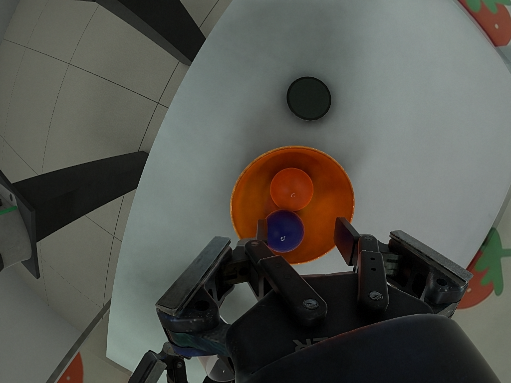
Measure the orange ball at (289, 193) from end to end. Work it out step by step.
True size ≈ 4.0 cm
Edges: (286, 209), (296, 168)
Size in pixels = √((296 − 286)² + (209 − 168)²) = 42 px
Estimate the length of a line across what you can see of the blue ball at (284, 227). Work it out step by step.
True size ≈ 4.0 cm
Edges: (283, 209), (287, 251)
Size in pixels = √((287 − 283)² + (251 − 209)²) = 42 px
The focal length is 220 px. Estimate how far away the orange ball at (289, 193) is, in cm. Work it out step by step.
Depth = focal length × true size / size in pixels = 220 × 4.0 / 42 = 21.0 cm
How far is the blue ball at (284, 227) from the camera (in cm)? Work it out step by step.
Depth = focal length × true size / size in pixels = 220 × 4.0 / 42 = 21.0 cm
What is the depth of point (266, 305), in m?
0.076
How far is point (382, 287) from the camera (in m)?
0.071
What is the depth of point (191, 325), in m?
0.068
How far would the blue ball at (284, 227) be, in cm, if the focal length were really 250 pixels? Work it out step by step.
Depth = focal length × true size / size in pixels = 250 × 4.0 / 42 = 23.8 cm
